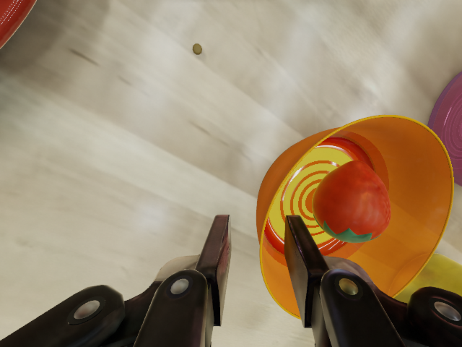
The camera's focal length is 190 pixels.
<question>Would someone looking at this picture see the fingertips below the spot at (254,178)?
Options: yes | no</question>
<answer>yes</answer>
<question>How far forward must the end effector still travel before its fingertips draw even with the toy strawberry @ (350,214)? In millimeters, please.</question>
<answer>10 millimeters.</answer>
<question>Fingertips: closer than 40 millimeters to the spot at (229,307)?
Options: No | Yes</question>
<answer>No</answer>
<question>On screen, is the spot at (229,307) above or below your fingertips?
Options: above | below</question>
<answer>below</answer>
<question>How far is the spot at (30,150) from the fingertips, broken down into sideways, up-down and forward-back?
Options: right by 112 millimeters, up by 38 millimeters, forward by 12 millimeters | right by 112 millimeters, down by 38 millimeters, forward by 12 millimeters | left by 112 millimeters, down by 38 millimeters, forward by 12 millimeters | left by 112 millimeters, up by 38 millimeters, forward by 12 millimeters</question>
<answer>left by 112 millimeters, up by 38 millimeters, forward by 12 millimeters</answer>
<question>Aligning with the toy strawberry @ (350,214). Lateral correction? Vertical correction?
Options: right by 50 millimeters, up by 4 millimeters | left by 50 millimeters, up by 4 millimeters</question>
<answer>right by 50 millimeters, up by 4 millimeters</answer>
